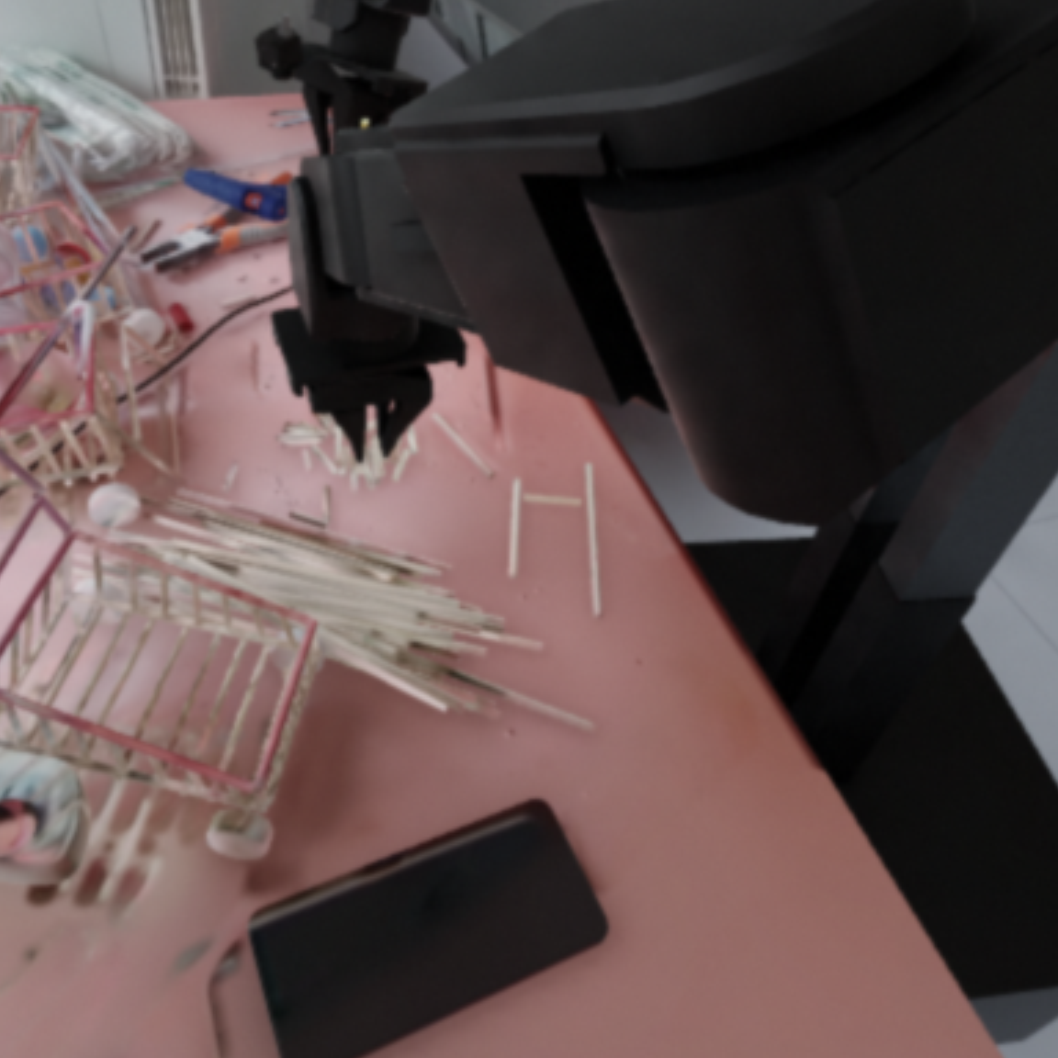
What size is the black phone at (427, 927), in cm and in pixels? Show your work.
Actual size ~ 15.8 cm
Opposite edges: (265, 1005), (575, 857)
Size in pixels = sqrt((575 - 265)**2 + (1005 - 857)**2) = 344 px
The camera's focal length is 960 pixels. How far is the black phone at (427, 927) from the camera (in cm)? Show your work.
Distance = focal length * actual size / size in pixels = 960 * 15.8 / 344 = 44.1 cm
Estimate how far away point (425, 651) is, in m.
0.57
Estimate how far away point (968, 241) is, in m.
0.19
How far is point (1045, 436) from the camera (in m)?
0.74
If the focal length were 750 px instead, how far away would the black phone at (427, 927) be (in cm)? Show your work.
Distance = focal length * actual size / size in pixels = 750 * 15.8 / 344 = 34.4 cm
